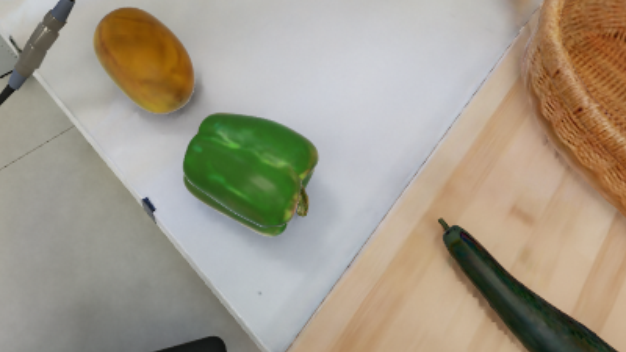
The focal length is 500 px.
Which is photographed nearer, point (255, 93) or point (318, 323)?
point (318, 323)

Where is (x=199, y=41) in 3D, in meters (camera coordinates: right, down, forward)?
(-0.100, -0.119, 0.434)

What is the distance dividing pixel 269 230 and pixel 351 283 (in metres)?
0.067

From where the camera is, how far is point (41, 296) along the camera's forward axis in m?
0.823

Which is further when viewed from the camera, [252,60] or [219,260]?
[252,60]

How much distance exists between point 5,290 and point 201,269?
646 millimetres

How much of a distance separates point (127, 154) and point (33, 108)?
2.363 feet

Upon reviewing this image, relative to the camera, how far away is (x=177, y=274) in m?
0.883

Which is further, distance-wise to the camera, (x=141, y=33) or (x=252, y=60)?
(x=252, y=60)

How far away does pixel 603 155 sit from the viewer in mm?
373

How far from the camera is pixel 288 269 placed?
365 mm

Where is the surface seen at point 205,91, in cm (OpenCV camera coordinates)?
(-9.0, -7.1, 41.4)

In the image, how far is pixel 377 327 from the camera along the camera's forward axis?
1.120 feet

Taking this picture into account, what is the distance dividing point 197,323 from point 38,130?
48.4 cm

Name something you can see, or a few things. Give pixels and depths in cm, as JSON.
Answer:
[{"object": "green bell pepper", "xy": [252, 186], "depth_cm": 31.8}, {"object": "yellow brown potato", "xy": [160, 88], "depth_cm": 35.9}, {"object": "green cucumber", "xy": [517, 308], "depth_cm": 32.9}]

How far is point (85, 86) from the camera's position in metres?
0.394

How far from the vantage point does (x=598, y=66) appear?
473 millimetres

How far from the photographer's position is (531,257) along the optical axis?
38.6 centimetres
